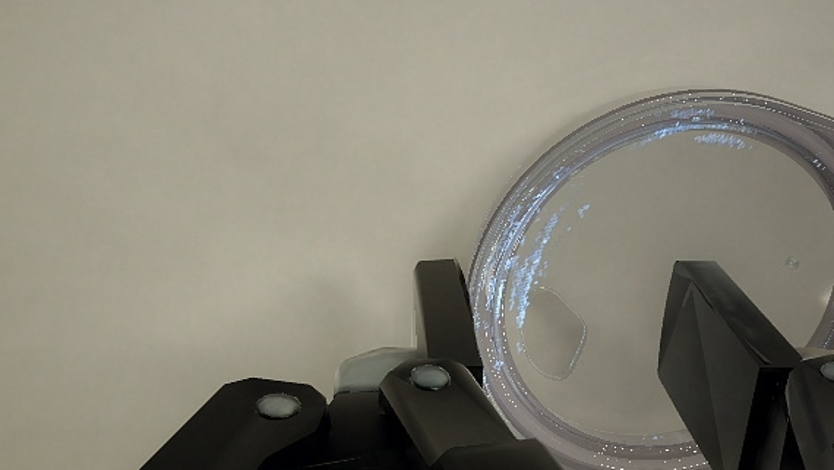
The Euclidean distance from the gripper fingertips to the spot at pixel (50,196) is 0.092 m.
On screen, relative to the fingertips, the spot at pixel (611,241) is higher.
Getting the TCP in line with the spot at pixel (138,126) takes 0.071 m left and 0.027 m up.
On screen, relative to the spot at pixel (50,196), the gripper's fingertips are lower.
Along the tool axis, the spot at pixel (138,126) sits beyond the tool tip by 0.025 m.
